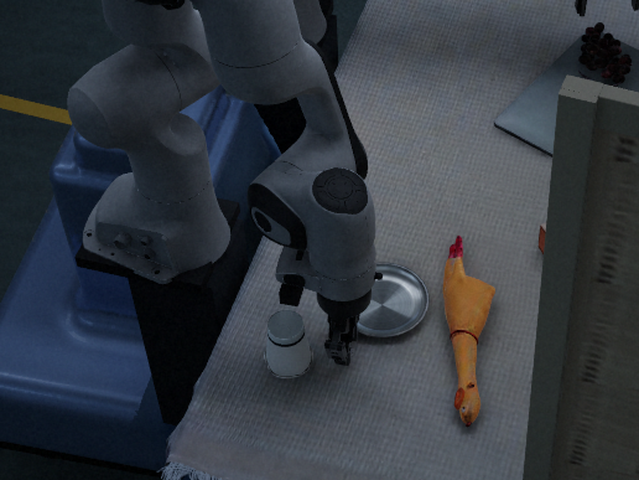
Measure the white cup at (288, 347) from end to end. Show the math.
Physical size: about 10.1 cm
Opposite edges: (288, 310), (288, 378)
Apparent size = 378 - 310 = 68 px
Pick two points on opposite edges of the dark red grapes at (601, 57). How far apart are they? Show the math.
Physical size: about 7.6 cm
Opposite edges: (589, 69), (620, 40)
Apparent size = sqrt((620 - 589)^2 + (69 - 40)^2) = 42 px
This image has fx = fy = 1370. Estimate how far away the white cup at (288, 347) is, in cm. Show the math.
Depth = focal length * physical size / apparent size = 1370 * 10.1 / 68 = 203.5 cm
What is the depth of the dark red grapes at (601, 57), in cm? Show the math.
Depth = focal length * physical size / apparent size = 1370 * 7.6 / 42 = 247.9 cm
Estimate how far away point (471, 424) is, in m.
1.909
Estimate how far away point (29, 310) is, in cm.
258.6
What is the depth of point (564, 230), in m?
1.104
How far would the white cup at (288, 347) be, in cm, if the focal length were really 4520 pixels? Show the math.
Depth = focal length * physical size / apparent size = 4520 * 10.1 / 68 = 671.4 cm
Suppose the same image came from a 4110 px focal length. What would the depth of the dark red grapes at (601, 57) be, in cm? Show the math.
Depth = focal length * physical size / apparent size = 4110 * 7.6 / 42 = 743.7 cm
